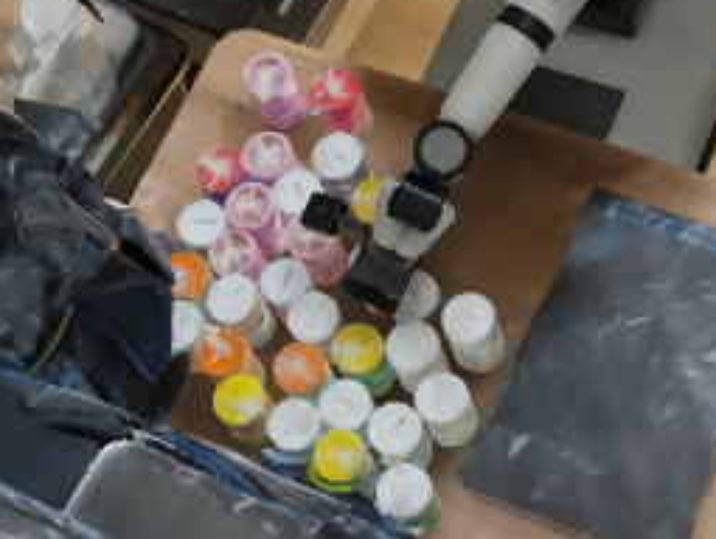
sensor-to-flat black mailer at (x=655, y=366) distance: 6 ft
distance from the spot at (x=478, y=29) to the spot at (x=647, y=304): 3 ft
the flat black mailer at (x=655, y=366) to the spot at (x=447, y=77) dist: 3 ft
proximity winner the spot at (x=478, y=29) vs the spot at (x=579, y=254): The spot at (x=579, y=254)
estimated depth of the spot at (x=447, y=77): 9 ft
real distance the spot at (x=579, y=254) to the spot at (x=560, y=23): 1 ft
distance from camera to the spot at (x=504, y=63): 6 ft
